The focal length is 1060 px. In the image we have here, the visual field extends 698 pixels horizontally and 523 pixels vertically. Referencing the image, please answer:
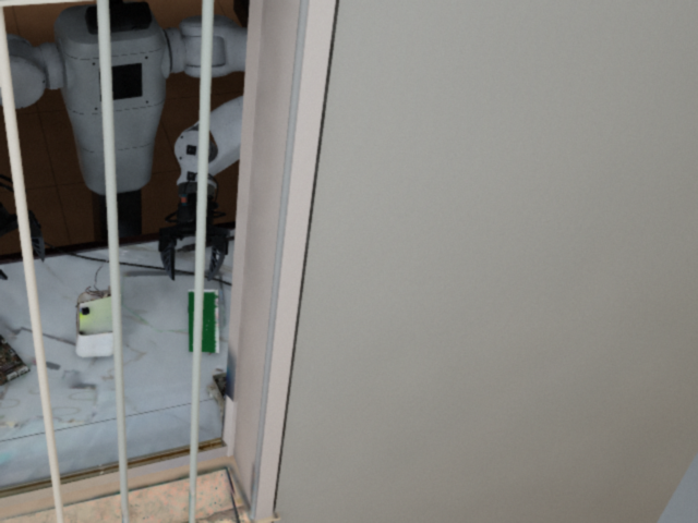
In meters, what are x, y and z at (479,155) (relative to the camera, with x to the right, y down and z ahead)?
(0.174, -0.142, 1.409)

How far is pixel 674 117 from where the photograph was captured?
149.4cm

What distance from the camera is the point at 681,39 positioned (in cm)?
139.1

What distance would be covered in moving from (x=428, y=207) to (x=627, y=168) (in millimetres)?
317

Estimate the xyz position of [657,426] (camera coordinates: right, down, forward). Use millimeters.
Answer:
(623, 334, 2137)

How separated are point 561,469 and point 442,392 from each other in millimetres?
478

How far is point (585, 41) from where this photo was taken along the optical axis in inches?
52.51

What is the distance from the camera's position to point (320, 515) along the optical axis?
75.34 inches

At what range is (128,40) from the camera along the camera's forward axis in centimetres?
213.4

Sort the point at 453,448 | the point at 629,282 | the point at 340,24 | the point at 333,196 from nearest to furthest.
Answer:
the point at 340,24
the point at 333,196
the point at 629,282
the point at 453,448

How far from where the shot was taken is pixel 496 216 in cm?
150.8

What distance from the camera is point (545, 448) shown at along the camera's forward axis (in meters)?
2.04

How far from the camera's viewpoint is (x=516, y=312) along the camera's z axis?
5.539 ft

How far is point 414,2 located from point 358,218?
32.3 cm

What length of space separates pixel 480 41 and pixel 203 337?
108.3 cm

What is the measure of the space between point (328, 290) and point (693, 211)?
61.0 cm

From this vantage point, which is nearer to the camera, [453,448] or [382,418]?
[382,418]

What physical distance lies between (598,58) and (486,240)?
31.4 cm

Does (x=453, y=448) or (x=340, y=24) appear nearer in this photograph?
(x=340, y=24)

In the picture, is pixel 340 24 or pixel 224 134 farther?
pixel 224 134

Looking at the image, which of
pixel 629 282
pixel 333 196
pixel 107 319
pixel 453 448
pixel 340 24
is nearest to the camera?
pixel 340 24

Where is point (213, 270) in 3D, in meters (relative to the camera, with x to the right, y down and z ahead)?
(-0.278, 0.019, 2.167)

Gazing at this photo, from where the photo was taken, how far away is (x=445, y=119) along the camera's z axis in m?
1.34
